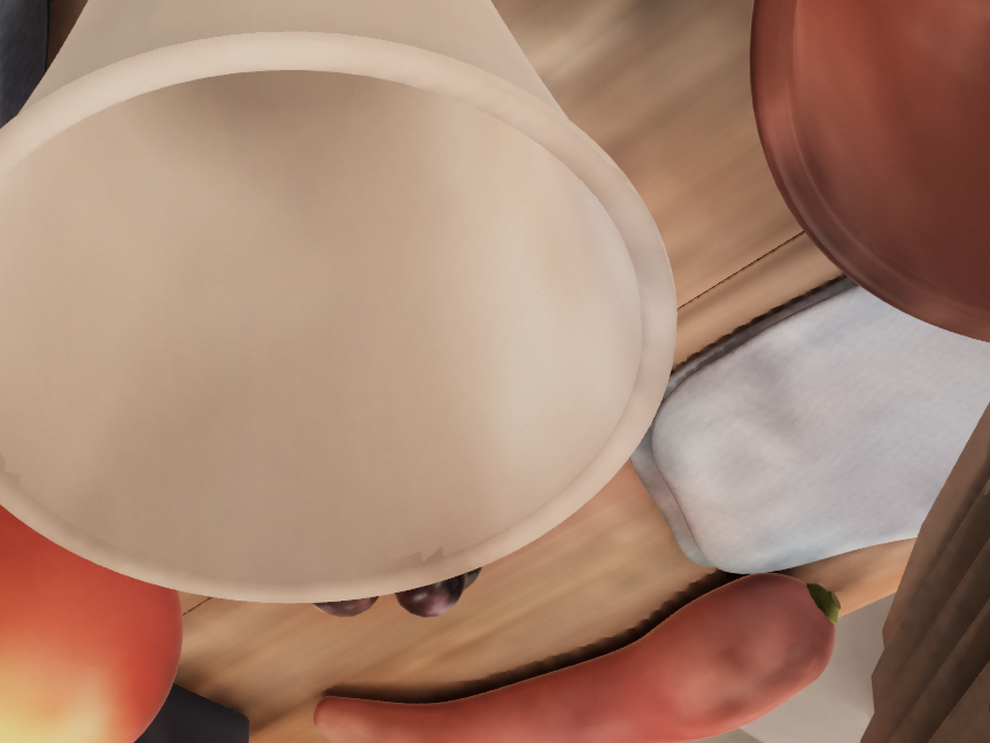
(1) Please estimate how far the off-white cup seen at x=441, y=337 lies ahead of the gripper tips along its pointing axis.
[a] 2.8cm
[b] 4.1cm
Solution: [b]
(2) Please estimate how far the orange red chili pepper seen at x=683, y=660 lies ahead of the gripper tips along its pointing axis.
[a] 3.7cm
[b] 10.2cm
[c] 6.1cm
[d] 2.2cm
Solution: [b]
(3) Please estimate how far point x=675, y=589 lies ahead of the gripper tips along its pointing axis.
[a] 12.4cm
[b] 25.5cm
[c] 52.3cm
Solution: [a]
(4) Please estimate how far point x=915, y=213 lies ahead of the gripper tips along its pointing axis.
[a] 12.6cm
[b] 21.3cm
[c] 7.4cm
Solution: [c]
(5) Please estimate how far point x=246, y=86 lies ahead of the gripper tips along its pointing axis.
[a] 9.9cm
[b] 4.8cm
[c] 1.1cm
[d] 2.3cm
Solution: [a]
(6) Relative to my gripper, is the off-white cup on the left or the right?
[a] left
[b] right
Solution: [b]
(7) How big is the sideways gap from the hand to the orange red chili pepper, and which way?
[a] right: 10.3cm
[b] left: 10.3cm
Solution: [a]
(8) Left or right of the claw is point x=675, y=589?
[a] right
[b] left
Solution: [a]
